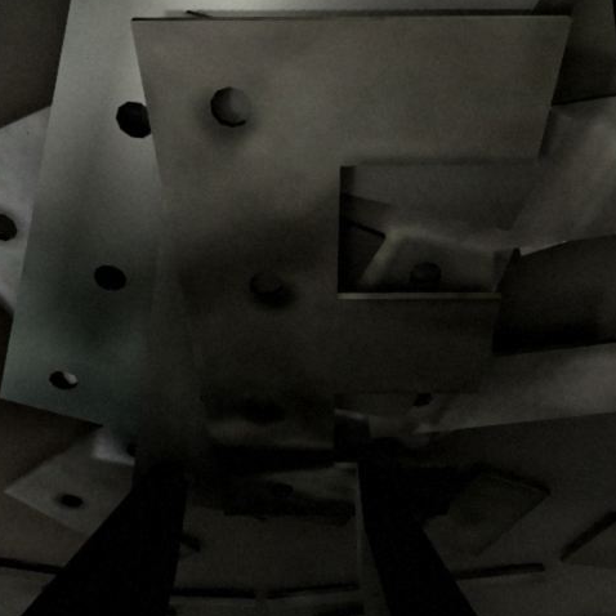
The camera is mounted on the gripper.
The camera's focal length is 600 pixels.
Is the pointing axis of your fingers within 5 cm of point (174, 124)? -> no
How far do I need to slide sideways to line up with the grey hinge leaf near (505, 81)? Reply in plain English. -> With respect to the gripper tips, the lateral displacement of the grey hinge leaf near (505, 81) is 3.0 cm right.
Advance the TCP 2 cm along its approach direction: would it remain short of the grey hinge leaf near (505, 81)? -> no
Give the along-axis distance from the fingertip plane to point (174, 124). Reply in plain English. -> The gripper's remaining advance to be level with point (174, 124) is 0.8 cm.
How far is point (512, 53) from my fingertips? Reply in plain English. -> Straight-line range from the fingertips to point (512, 53): 7.6 cm.
